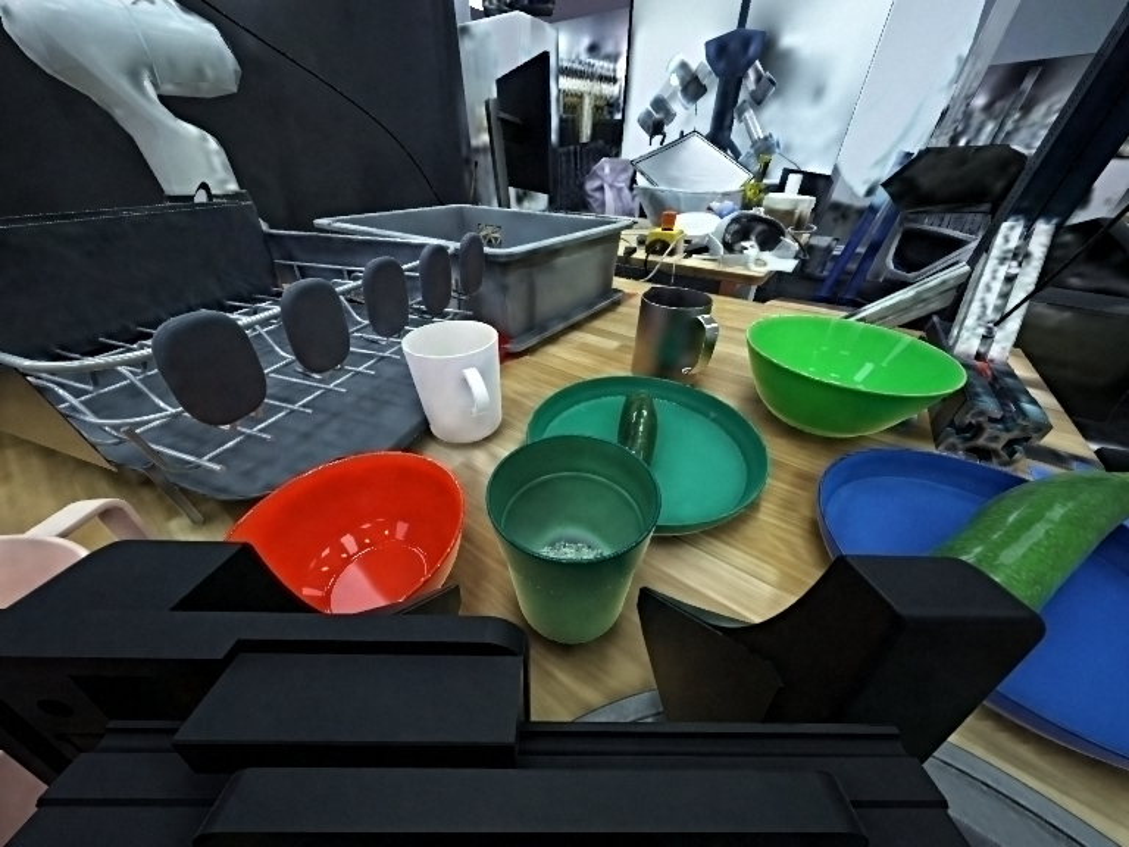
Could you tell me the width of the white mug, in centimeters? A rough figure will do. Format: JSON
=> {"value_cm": 6}
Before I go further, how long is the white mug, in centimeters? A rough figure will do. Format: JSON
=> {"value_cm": 10}
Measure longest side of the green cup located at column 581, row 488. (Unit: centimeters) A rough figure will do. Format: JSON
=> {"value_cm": 10}
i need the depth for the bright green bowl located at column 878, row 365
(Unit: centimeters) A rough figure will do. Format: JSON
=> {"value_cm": 35}
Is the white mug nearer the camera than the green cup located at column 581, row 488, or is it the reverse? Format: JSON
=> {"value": "green cup"}
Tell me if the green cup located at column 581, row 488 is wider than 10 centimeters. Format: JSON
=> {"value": false}
